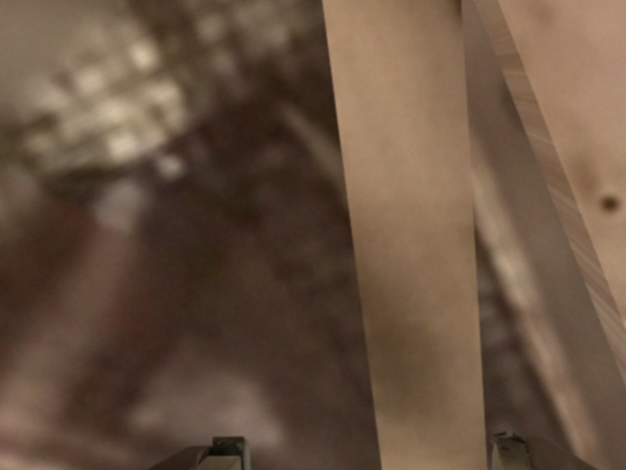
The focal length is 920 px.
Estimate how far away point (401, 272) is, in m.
0.083
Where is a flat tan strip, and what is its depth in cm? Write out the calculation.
Location: (432, 404)
Opposite edges: (361, 299), (477, 285)
Span in the image = √((477 - 361)² + (299 - 285)²) = 117 px
Actual span ≈ 1.1 cm
Depth = focal length × actual span / span in the image = 920 × 1.1 / 117 = 8.6 cm
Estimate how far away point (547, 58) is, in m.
0.068
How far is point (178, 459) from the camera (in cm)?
7.2
